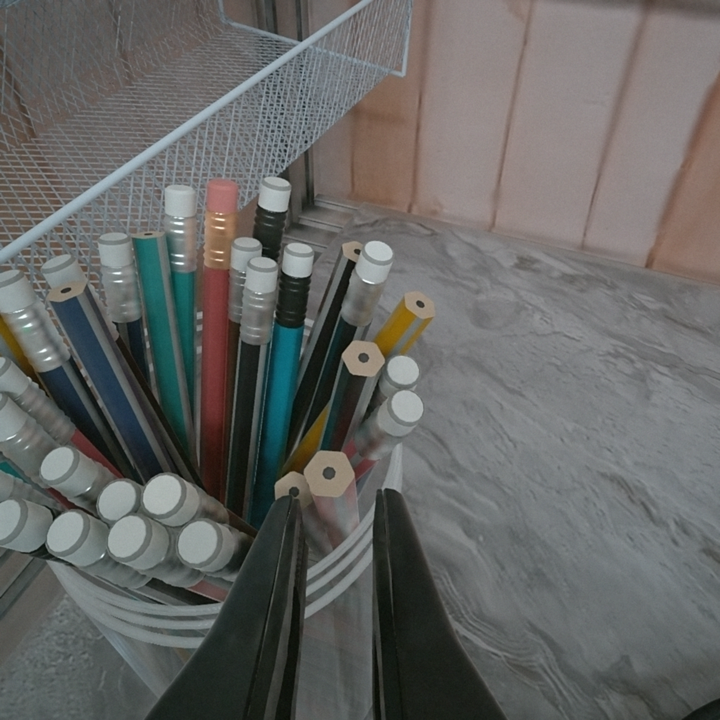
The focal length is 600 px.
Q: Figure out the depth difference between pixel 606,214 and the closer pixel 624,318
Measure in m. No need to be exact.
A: Pixel 606,214 is farther by 0.06 meters.
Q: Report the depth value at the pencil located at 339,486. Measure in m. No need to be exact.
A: I'd say 0.09 meters.
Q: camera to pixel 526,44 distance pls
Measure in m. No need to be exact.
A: Roughly 0.40 meters.
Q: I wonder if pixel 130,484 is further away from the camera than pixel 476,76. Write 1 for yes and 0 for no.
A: 0
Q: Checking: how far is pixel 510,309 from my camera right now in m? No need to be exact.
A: Pixel 510,309 sits about 0.39 meters away.
